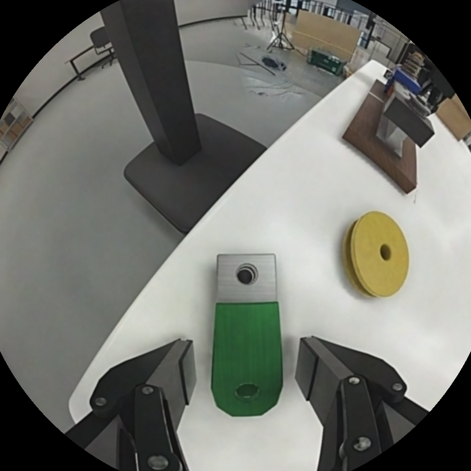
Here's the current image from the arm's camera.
Sideways distance, fingertips to the surface at <133, 309> (inches)? Reply in plain English. -> The off-center distance of the surface at <133, 309> from the gripper centerline is 2.6 inches to the left.
The surface at <146, 298> is the target. How far do I shift sideways and vertically to align (inches)? Reply in plain English. -> You point straight at the surface at <146, 298> after moving 2.3 inches to the left and 1.1 inches up.
Which side would I find the surface at <130, 313> on relative to my fingers, left or right? Reply in plain English. -> Measured against the claw, the surface at <130, 313> lies left.
Tell me the along-axis distance from the gripper's tips to the surface at <146, 298>. Answer in inches. Reply in plain English. -> The approach-axis offset between the TCP and the surface at <146, 298> is 0.5 inches.
